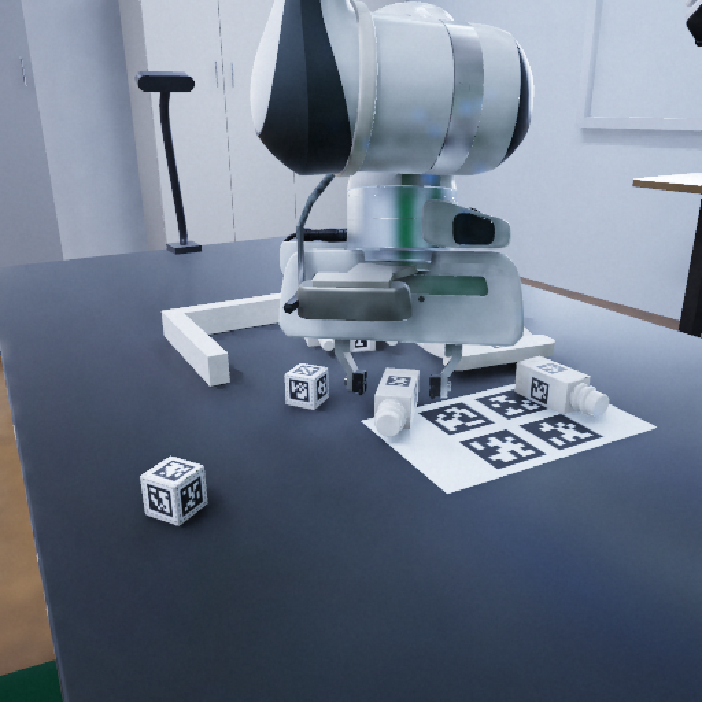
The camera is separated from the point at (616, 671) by 310 millimetres.
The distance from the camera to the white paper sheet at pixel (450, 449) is 511 millimetres.
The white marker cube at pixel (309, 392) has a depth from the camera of 574 millimetres.
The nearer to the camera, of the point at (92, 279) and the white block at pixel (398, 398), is the white block at pixel (398, 398).
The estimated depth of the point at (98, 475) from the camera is 481 millimetres.
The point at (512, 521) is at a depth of 422 millimetres.
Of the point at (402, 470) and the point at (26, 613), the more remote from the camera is the point at (26, 613).
